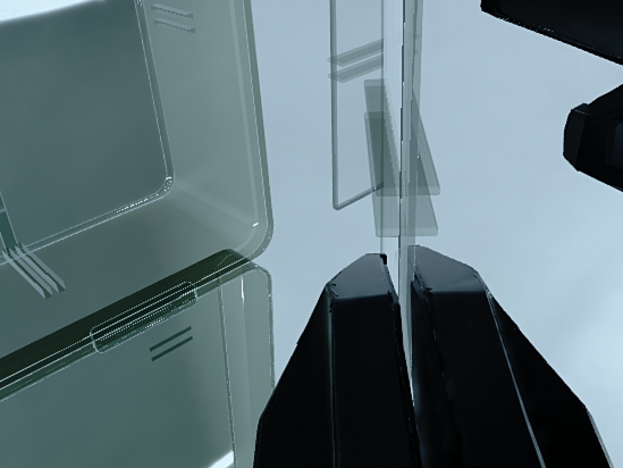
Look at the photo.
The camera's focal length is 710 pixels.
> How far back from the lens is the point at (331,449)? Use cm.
approximately 6.7 cm
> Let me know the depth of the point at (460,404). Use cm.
approximately 6.4 cm
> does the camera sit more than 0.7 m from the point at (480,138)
no
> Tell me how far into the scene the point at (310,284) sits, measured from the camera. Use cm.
approximately 27.5 cm
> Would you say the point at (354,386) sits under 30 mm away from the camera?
no
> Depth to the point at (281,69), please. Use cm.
approximately 22.7 cm
